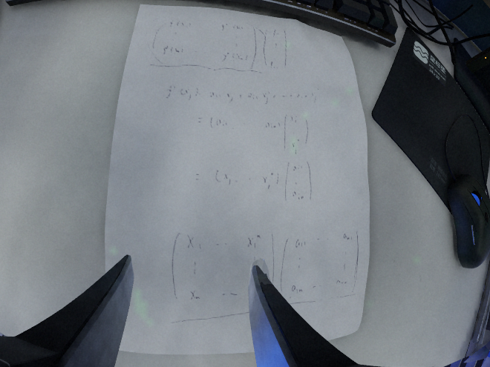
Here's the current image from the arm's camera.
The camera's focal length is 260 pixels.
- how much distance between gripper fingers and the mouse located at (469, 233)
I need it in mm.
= 308
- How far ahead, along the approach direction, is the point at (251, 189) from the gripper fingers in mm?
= 88
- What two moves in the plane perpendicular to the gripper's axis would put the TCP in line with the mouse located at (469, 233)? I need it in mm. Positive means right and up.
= +296, -60
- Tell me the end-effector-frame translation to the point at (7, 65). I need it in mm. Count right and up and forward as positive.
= -191, +105, +126
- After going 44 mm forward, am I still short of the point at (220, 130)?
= yes
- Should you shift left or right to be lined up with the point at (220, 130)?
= right
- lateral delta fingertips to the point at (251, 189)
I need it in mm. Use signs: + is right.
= +36
